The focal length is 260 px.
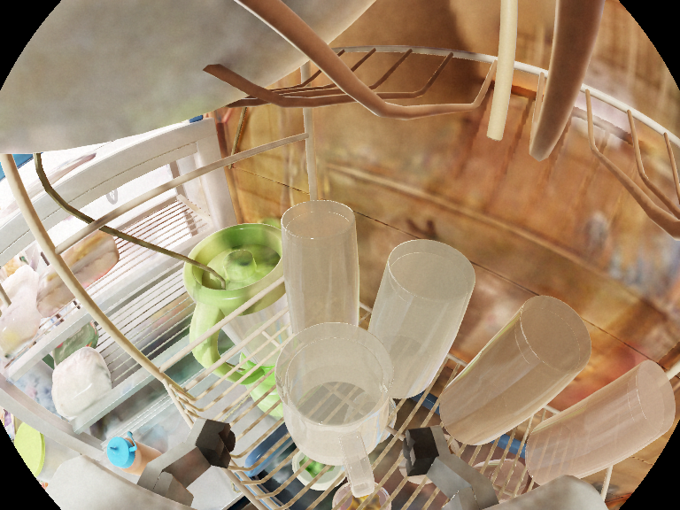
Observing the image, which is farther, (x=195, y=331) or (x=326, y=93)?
(x=195, y=331)

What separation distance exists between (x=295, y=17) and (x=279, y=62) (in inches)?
1.53

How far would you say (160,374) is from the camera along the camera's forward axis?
170 millimetres

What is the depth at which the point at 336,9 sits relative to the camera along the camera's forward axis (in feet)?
0.120

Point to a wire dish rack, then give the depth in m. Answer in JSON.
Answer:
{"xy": [554, 117], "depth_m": 0.015}

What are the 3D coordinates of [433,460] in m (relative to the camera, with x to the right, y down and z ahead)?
(0.036, 0.080, 0.075)

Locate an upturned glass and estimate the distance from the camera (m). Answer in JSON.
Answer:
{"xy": [554, 347], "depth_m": 0.099}

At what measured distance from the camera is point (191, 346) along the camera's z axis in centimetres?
19.3

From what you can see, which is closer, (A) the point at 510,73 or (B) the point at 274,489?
(A) the point at 510,73

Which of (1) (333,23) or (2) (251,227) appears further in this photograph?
(2) (251,227)

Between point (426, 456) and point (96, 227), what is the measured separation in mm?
199

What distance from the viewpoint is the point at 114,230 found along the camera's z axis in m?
0.136

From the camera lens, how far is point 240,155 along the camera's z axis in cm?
16.8

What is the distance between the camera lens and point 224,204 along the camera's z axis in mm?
382

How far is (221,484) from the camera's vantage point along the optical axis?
31.7 centimetres

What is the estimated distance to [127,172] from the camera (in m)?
0.241

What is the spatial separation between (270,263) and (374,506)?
295 millimetres

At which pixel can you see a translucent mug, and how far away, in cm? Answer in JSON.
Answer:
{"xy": [339, 366], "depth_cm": 12.3}

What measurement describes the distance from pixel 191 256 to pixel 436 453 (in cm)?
31.1

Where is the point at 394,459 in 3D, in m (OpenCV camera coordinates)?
(0.067, 0.252, 0.247)
